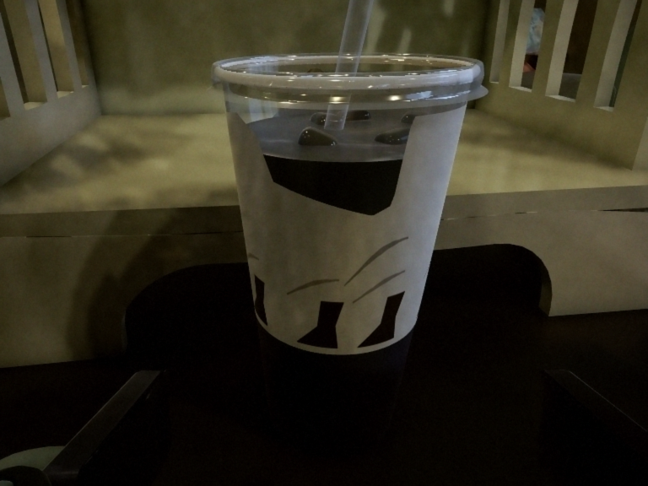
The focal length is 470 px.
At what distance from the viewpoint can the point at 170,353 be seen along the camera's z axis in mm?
266

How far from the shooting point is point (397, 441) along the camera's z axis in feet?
0.69

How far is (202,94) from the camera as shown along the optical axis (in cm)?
44.9

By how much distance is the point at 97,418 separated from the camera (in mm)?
87

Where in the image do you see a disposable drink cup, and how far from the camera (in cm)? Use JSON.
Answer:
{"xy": [323, 339], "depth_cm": 16.9}

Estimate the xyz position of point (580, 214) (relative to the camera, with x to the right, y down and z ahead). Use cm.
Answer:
(14.7, -1.6, 27.2)

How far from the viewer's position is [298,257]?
0.15 metres

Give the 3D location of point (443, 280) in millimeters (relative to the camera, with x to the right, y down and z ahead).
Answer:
(87, 27, 343)

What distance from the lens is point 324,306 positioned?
0.529 feet

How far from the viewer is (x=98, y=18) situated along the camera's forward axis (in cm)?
41.0

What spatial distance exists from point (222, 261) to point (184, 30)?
0.905ft

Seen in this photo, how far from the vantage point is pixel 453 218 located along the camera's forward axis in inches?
10.26

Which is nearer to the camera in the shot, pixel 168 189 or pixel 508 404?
pixel 508 404

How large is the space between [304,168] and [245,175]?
0.088ft

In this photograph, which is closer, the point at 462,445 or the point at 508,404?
the point at 462,445

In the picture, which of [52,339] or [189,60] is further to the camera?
[189,60]

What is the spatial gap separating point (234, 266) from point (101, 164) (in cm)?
11.7

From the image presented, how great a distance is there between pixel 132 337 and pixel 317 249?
0.18 meters
